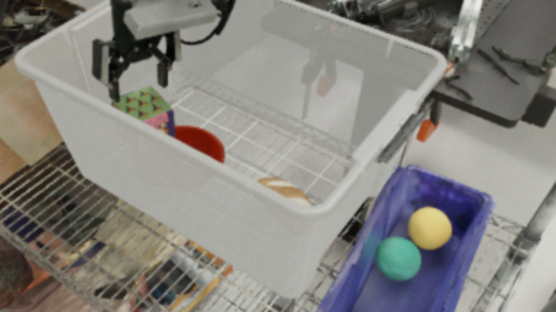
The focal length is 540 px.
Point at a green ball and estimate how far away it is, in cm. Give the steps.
Position in the image: (390, 254)
Edges: (375, 259), (421, 259)
Size in pixels = 421 − 375 = 46 px
Real size ≈ 6.6 cm
Distance = focal length × real size ÷ size in pixels = 540 × 6.6 ÷ 46 = 77.5 cm
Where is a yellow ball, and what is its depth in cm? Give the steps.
Position in the image: (436, 234)
Edges: (408, 228), (451, 228)
Size in pixels = 451 − 408 = 43 px
Real size ≈ 6.3 cm
Distance = focal length × real size ÷ size in pixels = 540 × 6.3 ÷ 43 = 79.1 cm
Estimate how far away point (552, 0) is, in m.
1.29
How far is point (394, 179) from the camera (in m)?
0.79
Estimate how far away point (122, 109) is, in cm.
89.0
